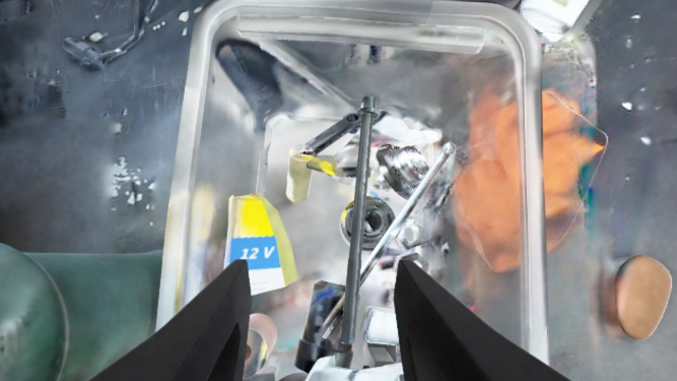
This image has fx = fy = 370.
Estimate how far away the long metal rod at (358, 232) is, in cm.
25.6
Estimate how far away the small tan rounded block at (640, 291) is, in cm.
29.8
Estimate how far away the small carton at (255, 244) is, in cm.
22.3
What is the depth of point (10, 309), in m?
0.110
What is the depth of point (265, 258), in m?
0.220
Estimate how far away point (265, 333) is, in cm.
25.3
